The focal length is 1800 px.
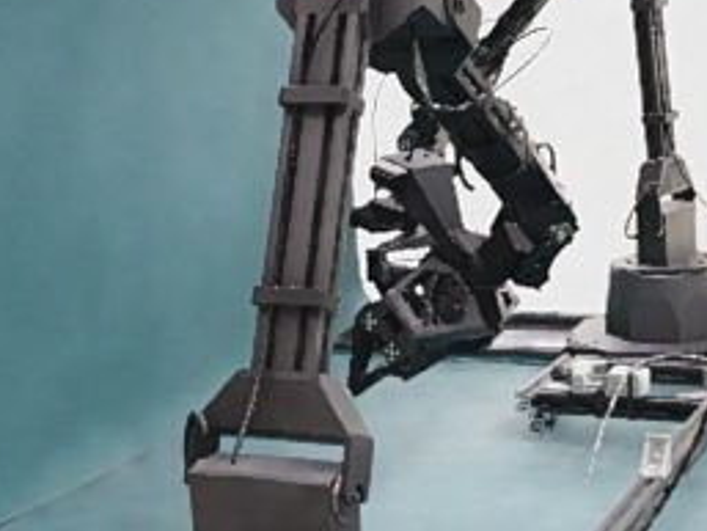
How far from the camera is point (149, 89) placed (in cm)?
168.1

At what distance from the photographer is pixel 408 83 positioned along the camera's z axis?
1.173 meters

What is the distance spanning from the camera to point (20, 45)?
148.9 cm

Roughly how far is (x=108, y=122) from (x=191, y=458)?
0.659m

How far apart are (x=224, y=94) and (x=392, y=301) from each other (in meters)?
0.528

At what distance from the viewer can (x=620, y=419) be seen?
5.416ft

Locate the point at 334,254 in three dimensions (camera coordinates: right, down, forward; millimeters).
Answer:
(-10, -6, 1017)

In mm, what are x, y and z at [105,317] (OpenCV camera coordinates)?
(-217, 47, 1614)

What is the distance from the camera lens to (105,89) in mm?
1611

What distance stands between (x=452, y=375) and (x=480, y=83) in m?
0.718

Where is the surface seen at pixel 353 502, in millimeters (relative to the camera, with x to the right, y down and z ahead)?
(0, 128, 976)

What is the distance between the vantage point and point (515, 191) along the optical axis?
1286mm

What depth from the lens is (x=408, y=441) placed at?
5.328ft

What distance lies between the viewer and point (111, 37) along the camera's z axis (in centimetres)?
161.8

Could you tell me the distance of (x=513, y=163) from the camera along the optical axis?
1247mm
